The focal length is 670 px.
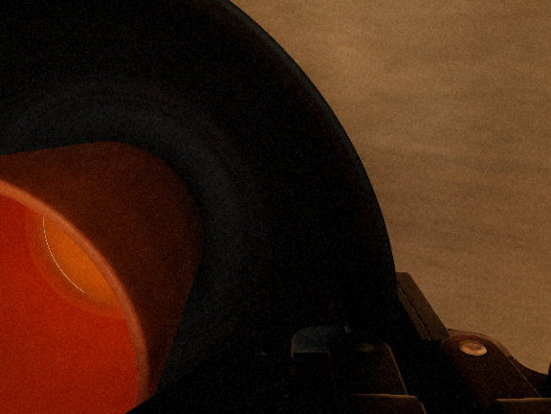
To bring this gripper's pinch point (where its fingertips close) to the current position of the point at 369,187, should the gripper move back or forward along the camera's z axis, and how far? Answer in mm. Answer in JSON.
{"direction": "back", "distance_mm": 36}

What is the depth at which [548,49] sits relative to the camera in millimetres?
210

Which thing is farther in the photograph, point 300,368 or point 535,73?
point 535,73

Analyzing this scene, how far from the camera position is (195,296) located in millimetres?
216

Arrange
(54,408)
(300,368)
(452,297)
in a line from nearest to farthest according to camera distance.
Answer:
1. (300,368)
2. (54,408)
3. (452,297)

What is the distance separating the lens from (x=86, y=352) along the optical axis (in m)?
0.194

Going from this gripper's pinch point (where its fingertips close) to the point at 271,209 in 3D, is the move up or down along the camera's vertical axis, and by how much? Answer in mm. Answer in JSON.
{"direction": "up", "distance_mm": 24}

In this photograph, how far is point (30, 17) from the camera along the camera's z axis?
18.0cm

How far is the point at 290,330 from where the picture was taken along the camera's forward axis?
0.202 meters

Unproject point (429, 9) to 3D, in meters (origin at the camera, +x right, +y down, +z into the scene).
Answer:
(0.048, -0.062, 0.212)

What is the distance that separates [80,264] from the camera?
0.704 ft

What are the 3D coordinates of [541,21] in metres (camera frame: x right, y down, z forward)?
(0.082, -0.057, 0.208)

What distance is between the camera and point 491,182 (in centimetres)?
22.3

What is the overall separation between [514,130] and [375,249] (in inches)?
3.83

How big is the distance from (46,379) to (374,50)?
5.54 inches

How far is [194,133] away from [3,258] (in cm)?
6.8

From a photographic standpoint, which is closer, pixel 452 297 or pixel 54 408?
pixel 54 408

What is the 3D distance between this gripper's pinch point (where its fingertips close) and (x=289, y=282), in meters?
0.039

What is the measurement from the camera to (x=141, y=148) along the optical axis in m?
0.204

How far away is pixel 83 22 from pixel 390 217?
0.117 metres

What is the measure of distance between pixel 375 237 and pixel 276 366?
0.038 m

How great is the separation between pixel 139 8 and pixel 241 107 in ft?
0.126

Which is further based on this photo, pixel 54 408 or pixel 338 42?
pixel 338 42

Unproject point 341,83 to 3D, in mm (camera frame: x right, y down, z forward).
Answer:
(22, -41, 222)

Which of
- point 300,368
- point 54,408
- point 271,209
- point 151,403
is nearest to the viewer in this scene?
point 151,403

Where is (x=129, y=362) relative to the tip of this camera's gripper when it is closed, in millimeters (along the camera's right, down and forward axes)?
(-63, 17, 14)

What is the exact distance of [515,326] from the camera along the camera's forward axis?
23.5 cm
